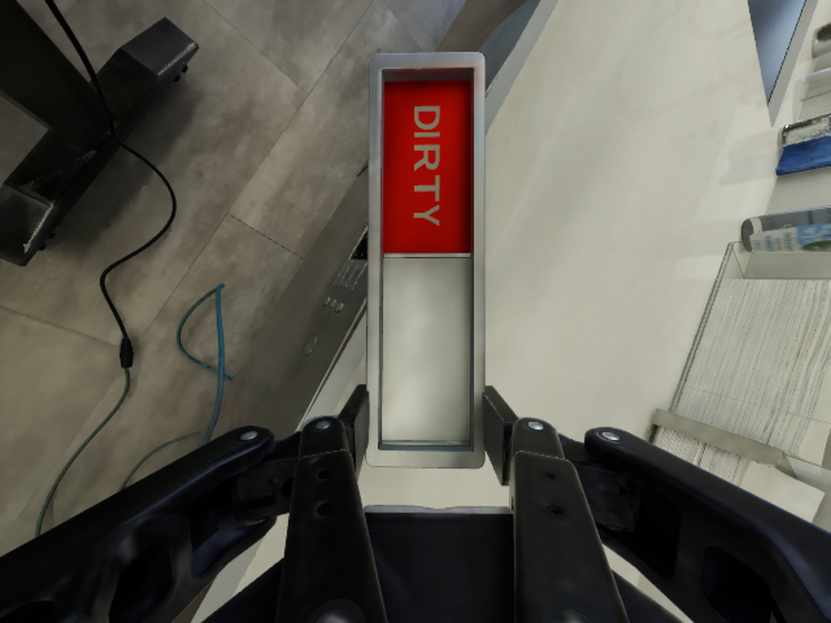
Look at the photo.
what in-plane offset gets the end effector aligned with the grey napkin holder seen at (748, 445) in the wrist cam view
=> 372mm to the right and 122mm down
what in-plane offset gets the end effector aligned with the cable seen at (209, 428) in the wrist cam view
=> 288mm to the left and 139mm down
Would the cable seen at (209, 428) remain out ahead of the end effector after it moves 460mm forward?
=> no
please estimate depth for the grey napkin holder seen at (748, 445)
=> 319mm
